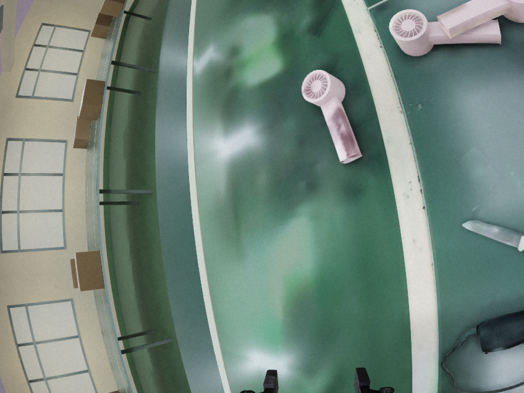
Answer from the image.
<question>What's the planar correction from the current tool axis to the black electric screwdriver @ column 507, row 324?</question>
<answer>right 246 millimeters, then down 26 millimeters</answer>
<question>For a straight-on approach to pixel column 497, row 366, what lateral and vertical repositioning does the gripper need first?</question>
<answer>right 272 millimeters, then down 108 millimeters</answer>
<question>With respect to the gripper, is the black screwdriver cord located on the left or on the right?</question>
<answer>right</answer>
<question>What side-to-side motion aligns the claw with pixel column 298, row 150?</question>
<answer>left 24 millimeters</answer>
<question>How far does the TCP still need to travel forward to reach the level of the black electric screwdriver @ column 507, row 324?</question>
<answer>91 millimeters</answer>
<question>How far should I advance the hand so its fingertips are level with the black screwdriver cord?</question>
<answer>129 millimeters</answer>
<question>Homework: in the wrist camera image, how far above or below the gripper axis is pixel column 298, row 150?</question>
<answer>up 206 millimeters</answer>
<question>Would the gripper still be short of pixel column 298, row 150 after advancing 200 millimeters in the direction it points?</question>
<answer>yes</answer>
